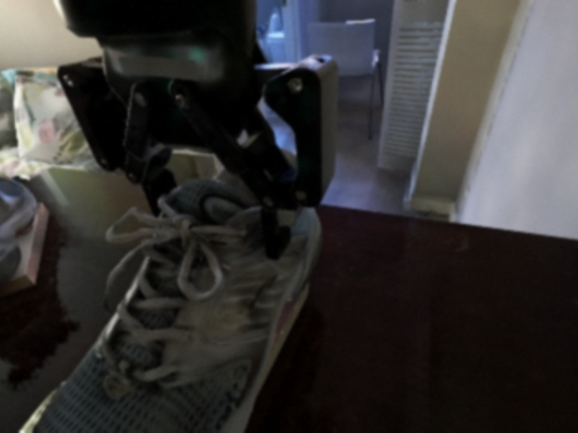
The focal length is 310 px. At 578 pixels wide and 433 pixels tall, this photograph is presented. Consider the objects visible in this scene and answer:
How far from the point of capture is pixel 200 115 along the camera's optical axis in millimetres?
131

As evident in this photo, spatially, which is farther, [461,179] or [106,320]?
[461,179]

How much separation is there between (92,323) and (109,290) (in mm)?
185

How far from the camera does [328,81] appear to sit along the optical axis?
118 mm

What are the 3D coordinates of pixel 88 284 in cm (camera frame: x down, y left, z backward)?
(8.2, 23.9, -36.1)

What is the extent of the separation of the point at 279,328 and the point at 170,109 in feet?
0.64

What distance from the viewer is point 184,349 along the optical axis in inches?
6.16

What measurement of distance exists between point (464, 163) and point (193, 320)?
5.089 feet

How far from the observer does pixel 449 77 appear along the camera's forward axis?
49.19 inches

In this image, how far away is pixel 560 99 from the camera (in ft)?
2.16

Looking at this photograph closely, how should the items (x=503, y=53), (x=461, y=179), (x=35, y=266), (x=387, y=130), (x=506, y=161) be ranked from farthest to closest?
(x=387, y=130)
(x=461, y=179)
(x=503, y=53)
(x=506, y=161)
(x=35, y=266)

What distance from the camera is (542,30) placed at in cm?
81.8

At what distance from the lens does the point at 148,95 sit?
136mm

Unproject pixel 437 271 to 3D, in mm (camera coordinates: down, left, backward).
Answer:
(58, -156, -335)

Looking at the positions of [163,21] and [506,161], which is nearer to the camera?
[163,21]

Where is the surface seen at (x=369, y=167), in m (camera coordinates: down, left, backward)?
(-0.317, -0.520, -2.045)

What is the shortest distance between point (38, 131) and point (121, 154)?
5.926ft

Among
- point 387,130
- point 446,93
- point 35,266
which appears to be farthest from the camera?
point 387,130

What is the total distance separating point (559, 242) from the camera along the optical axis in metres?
0.35

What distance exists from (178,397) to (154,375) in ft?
0.06

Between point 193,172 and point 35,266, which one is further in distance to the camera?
point 193,172

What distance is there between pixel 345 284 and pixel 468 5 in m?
1.25

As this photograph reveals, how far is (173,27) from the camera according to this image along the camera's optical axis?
0.10 metres
